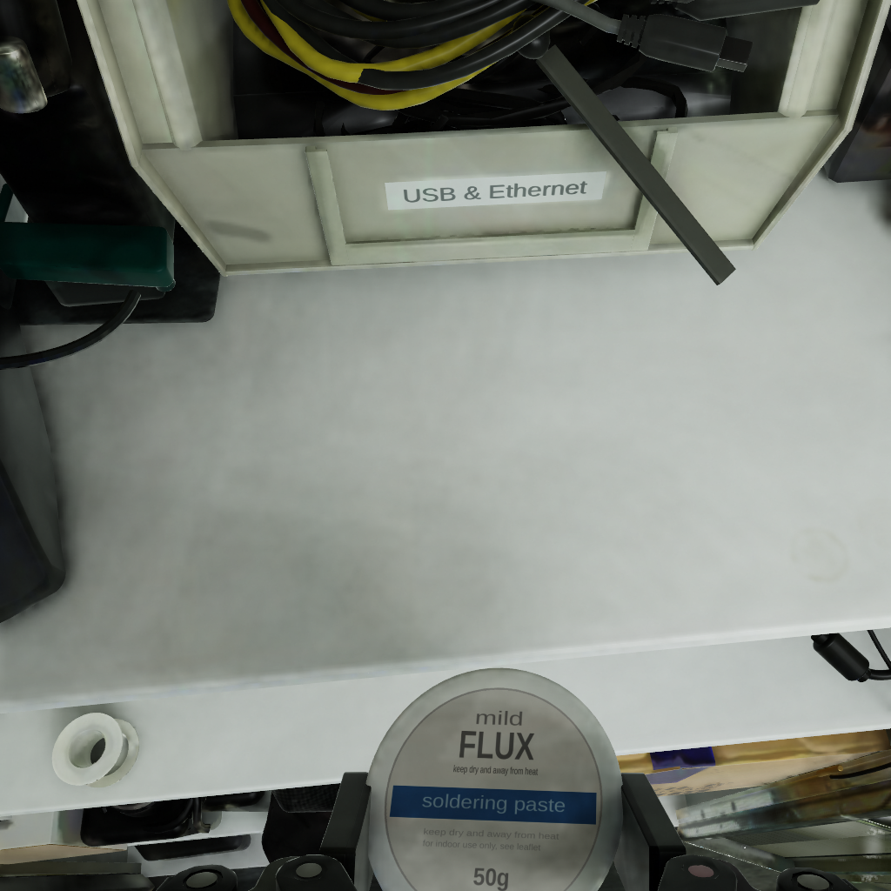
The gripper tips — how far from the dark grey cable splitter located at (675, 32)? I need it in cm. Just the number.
19.1
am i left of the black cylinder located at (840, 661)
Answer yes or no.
Yes.
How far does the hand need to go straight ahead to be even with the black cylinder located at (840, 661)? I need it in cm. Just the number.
29.2
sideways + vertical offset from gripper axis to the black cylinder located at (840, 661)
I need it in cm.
right by 22.5 / down by 6.0
